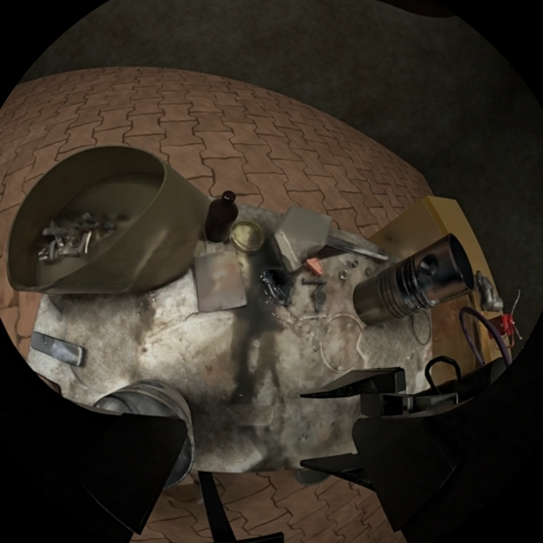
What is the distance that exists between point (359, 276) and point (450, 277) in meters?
0.241

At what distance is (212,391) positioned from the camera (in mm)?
281

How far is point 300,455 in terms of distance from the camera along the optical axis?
27.9 cm

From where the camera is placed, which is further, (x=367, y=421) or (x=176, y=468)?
(x=176, y=468)

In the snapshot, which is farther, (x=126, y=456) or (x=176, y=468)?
(x=176, y=468)

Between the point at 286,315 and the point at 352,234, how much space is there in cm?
29.4

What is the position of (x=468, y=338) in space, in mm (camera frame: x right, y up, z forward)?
(256, -87, 191)

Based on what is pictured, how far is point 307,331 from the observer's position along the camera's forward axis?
37.7cm

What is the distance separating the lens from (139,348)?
0.864 feet

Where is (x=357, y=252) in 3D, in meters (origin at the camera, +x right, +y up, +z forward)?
(0.203, 0.045, 0.488)

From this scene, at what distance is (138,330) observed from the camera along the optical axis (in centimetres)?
27.2

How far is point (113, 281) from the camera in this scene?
8.63 inches

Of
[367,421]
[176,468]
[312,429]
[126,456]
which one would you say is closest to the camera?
[126,456]

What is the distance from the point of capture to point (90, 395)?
0.202 meters

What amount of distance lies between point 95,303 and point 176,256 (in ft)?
0.507

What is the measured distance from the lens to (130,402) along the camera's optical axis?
5.62 inches

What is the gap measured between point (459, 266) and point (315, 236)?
0.292m
